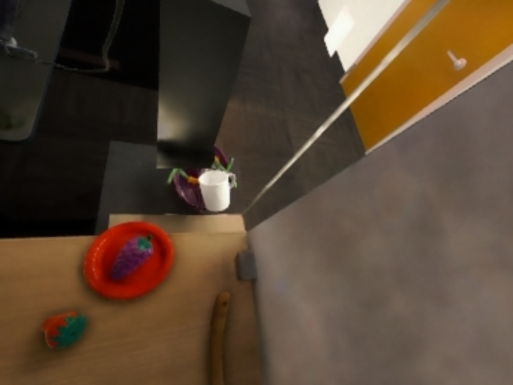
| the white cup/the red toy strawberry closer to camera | red toy strawberry |
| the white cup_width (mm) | 69 |
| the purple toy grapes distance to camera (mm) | 368 |
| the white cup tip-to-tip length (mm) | 106 |
